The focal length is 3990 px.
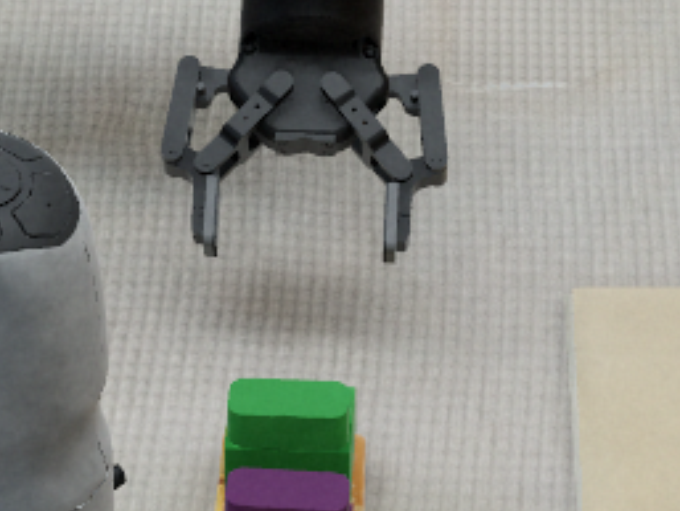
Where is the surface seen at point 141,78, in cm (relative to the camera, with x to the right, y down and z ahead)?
(-11.5, -10.3, 231.6)

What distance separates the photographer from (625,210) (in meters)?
2.222

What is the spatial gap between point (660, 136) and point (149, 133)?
0.953 ft

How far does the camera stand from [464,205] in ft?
7.309

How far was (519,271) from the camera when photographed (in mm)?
2181

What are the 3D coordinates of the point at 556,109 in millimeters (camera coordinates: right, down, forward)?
(125, -84, 2299)

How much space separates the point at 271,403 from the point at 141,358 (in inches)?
6.72

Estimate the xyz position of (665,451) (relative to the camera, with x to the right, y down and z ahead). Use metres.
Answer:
(0.166, 0.100, 2.050)

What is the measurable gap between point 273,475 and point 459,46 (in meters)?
0.481

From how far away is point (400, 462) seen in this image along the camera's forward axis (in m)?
2.057

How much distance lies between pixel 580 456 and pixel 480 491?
2.17 inches

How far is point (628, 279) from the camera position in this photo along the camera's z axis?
2.175 metres

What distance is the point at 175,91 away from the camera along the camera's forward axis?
2.068m

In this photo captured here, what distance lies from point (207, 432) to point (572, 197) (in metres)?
0.283

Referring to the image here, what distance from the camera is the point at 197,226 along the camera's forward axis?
80.52 inches

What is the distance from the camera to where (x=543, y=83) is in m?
2.320

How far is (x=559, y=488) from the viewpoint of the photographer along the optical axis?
2.040 meters
